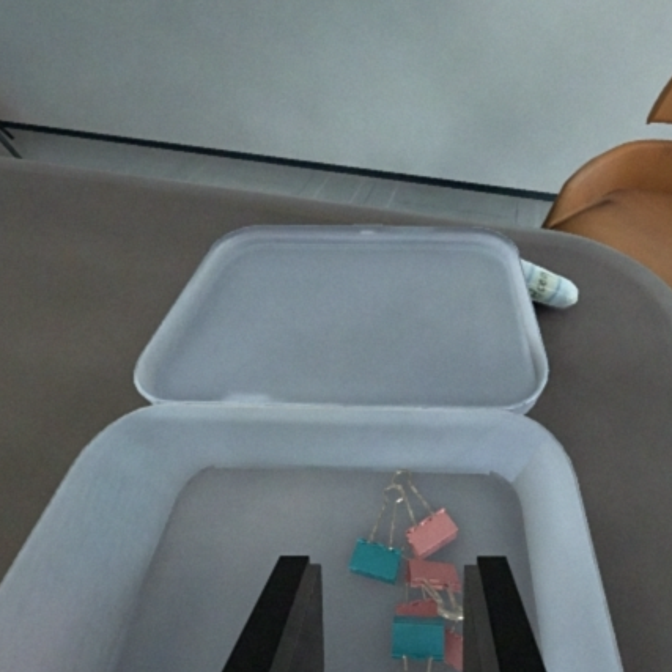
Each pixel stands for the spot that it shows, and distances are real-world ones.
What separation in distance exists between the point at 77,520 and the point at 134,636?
7.5 cm

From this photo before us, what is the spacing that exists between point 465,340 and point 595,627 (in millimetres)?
139

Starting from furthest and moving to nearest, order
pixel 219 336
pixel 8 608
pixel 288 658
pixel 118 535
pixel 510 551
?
1. pixel 219 336
2. pixel 118 535
3. pixel 510 551
4. pixel 8 608
5. pixel 288 658

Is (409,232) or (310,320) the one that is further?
(409,232)

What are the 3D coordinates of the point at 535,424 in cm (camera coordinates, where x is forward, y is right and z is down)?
(16.7, 9.7, 4.1)

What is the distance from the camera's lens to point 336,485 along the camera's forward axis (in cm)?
25.3

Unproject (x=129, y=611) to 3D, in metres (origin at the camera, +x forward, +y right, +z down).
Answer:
(0.240, -0.096, 0.137)

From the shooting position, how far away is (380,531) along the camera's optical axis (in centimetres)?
23.2

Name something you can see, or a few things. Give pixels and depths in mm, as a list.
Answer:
- blue binder clip (416, 644): 188 mm

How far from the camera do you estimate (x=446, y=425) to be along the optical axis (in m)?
0.192

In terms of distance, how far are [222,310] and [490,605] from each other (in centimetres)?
23.7

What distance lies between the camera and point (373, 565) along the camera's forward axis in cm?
21.4

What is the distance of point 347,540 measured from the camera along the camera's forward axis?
0.768ft

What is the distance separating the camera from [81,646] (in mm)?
214

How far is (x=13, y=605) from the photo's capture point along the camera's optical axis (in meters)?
0.186

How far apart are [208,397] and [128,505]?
6.4 centimetres

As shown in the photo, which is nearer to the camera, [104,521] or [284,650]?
[284,650]

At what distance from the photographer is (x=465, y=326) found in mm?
231
